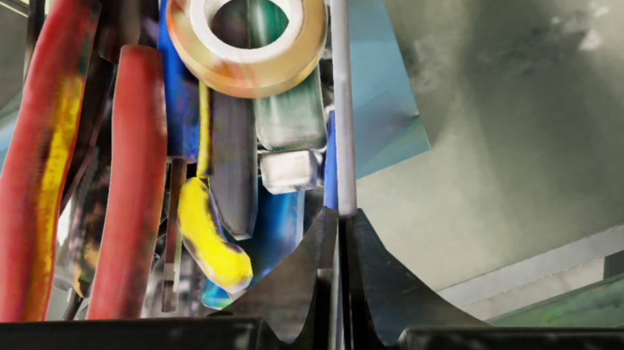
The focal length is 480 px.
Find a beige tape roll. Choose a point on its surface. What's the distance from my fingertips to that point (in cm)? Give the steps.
Where the fingertips would meet: pixel (340, 205), depth: about 14.2 cm
Beige tape roll: pixel (187, 29), depth: about 14.7 cm
Forward = object depth - fingertip depth = 14.7 - 14.2 = 0.5 cm
Right of the fingertips: about -4.7 cm
Down from the fingertips: about -5.4 cm
Straight-line distance = sqrt(forward^2 + right^2 + down^2) = sqrt(0.5^2 + (-4.7)^2 + (-5.4)^2) = 7.2 cm
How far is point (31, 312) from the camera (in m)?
0.130
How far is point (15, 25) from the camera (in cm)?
19.7
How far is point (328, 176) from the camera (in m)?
0.156
